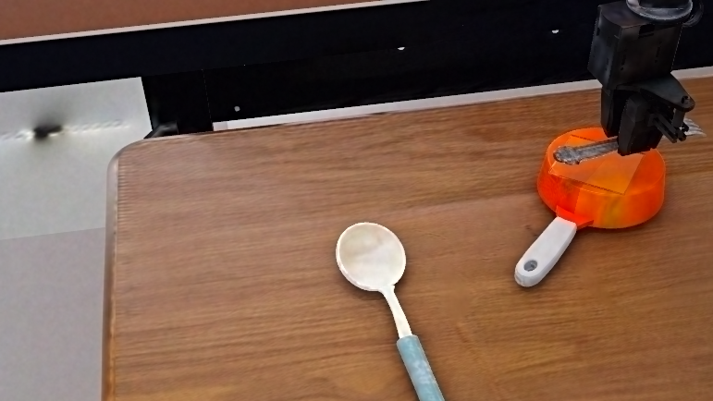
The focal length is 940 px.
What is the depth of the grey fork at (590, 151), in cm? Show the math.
Physical size ≈ 4.7 cm
Endpoints: (553, 157), (617, 148)
Size in pixels = √((617 - 553)² + (157 - 148)²) = 65 px
Depth = focal length × physical size / size in pixels = 940 × 4.7 / 65 = 68.0 cm
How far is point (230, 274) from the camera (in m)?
0.640
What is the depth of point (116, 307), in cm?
62.0
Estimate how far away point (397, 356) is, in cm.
58.3
